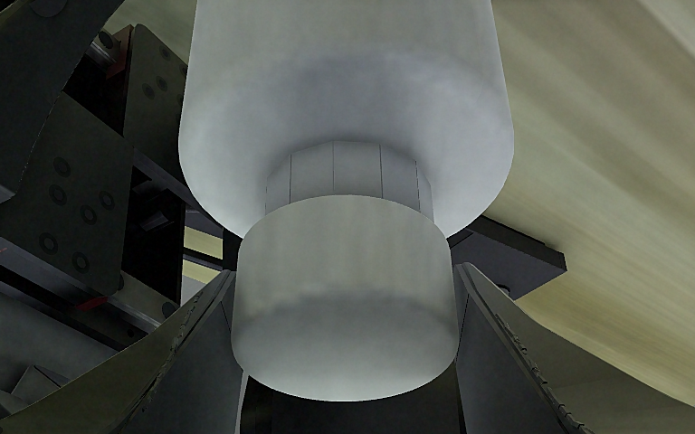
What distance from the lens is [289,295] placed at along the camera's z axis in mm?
125

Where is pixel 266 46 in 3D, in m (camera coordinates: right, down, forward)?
(-0.014, -0.030, 0.143)

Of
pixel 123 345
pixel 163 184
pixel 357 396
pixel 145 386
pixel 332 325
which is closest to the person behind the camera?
pixel 145 386

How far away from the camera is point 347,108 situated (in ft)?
0.477

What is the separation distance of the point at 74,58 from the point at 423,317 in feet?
0.321

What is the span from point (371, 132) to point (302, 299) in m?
0.039

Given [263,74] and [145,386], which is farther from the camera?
[263,74]

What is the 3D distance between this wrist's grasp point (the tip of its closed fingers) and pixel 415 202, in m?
0.017

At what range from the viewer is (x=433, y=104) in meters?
0.146

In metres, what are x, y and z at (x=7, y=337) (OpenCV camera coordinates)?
(-0.075, 0.027, 0.179)

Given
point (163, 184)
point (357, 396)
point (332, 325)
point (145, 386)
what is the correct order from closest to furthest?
point (145, 386) → point (332, 325) → point (357, 396) → point (163, 184)

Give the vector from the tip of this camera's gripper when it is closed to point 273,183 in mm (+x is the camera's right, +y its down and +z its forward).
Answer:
(-13, -14, 9)

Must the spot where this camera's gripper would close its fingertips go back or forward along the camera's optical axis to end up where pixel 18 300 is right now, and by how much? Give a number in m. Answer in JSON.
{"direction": "forward", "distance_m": 0.041}

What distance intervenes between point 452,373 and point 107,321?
0.451 ft

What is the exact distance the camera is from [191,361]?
11.0cm

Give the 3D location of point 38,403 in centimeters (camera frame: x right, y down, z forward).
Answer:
(-3.4, 2.0, 8.9)

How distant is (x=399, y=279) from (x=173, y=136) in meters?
0.133

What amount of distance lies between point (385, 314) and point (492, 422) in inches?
0.94

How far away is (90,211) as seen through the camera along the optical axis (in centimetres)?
19.5

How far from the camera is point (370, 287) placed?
124mm

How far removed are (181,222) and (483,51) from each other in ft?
0.409

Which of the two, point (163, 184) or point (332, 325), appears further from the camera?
point (163, 184)

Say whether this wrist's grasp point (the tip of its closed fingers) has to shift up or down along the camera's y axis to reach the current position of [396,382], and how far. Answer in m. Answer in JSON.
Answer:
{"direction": "down", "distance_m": 0.022}

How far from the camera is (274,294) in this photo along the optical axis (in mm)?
126

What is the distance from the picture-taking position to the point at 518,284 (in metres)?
0.425

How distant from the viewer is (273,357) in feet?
0.455
